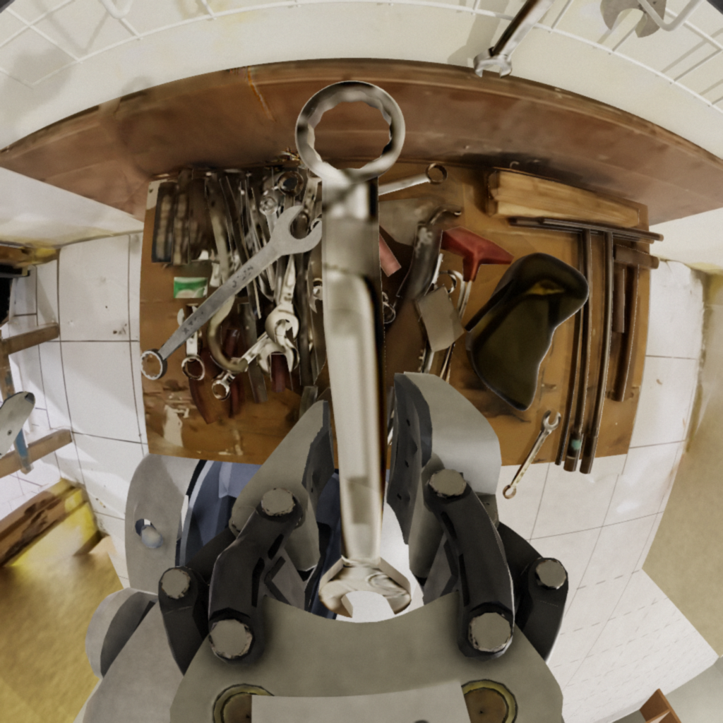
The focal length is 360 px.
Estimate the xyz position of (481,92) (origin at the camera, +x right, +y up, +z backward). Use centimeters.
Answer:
(10.0, 22.4, -23.2)

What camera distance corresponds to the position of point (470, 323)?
1.204 ft

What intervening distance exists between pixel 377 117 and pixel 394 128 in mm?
269

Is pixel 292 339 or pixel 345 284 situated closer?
pixel 345 284

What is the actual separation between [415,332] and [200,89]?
0.313 metres

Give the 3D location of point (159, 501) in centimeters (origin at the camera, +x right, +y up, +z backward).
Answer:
(-34.8, -24.2, -52.6)

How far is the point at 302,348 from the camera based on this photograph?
0.375 m

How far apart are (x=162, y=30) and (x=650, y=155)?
469 mm

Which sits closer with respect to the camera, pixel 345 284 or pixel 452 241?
pixel 345 284

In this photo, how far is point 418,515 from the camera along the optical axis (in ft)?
0.269

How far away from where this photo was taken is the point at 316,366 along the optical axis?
394 millimetres

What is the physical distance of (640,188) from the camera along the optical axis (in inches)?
14.03

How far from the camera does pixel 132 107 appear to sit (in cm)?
21.8

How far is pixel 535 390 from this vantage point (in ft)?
1.304

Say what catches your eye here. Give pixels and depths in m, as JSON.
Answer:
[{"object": "light brown wooden block", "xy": [510, 192], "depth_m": 0.322}, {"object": "long silver wrench", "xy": [365, 339], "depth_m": 0.106}, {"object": "white wire grid rack", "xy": [481, 12], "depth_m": 0.143}]

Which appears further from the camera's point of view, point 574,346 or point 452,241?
point 574,346

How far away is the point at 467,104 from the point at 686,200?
1.299 ft

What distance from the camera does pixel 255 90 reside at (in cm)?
23.1
